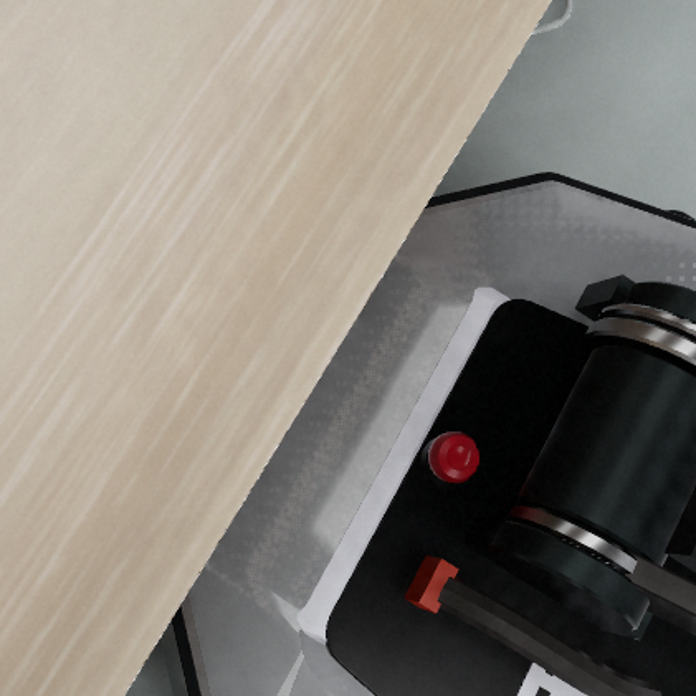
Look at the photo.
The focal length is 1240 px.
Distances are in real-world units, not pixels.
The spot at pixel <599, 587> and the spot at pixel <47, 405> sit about 20 in from each other.
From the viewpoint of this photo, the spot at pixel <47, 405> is 9 in away.
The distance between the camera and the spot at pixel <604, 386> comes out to 28 in.
